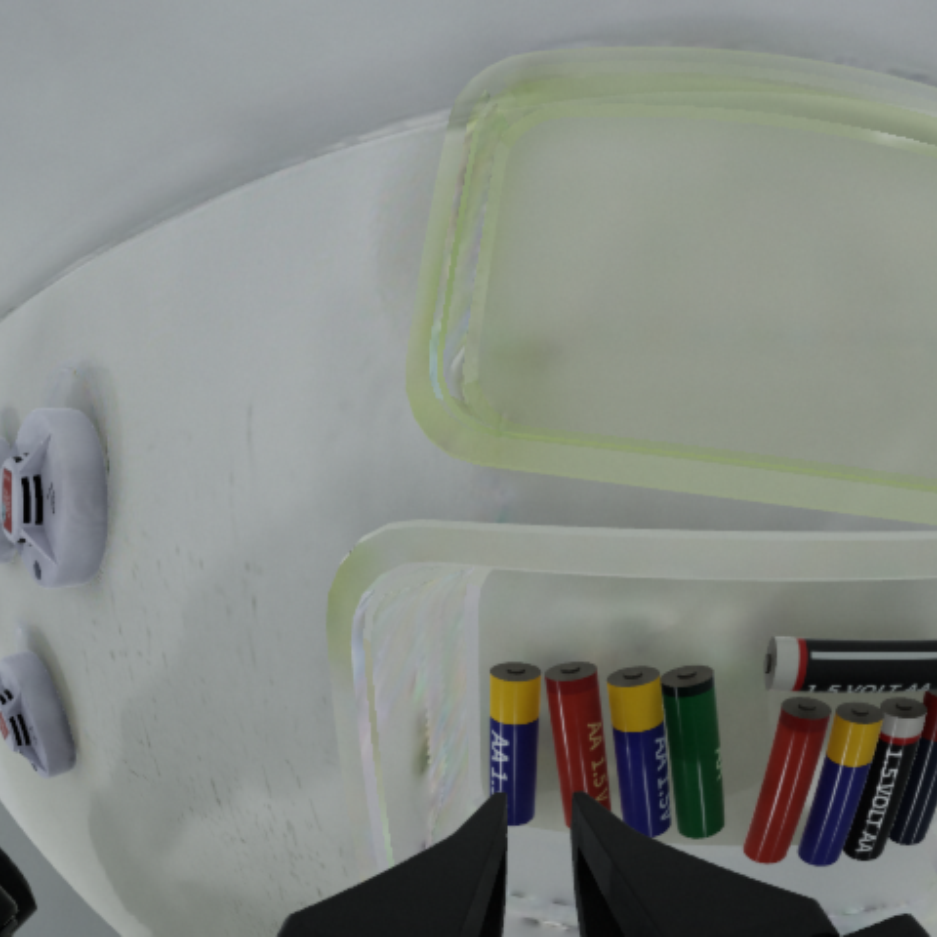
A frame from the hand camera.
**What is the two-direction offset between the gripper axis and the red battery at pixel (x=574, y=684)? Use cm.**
Right 0.9cm, up 2.9cm

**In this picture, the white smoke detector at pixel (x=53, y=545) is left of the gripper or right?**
Left

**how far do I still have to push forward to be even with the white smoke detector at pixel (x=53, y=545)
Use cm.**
~7.4cm

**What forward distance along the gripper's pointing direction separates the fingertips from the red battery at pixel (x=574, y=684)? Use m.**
~0.015m

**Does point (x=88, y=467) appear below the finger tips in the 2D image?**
No

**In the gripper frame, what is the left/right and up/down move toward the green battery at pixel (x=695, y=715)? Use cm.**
Right 3.8cm, up 2.2cm

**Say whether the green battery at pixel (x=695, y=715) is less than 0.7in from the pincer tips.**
No

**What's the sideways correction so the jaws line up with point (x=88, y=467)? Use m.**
Left 0.211m

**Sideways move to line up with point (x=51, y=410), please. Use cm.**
Left 24.3cm

